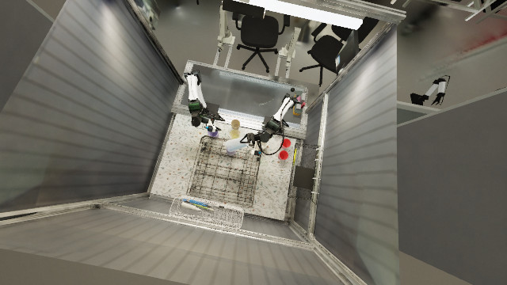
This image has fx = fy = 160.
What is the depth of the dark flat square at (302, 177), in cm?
109.6
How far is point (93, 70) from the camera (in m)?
0.713
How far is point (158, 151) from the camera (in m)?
1.381
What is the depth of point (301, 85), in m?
1.609
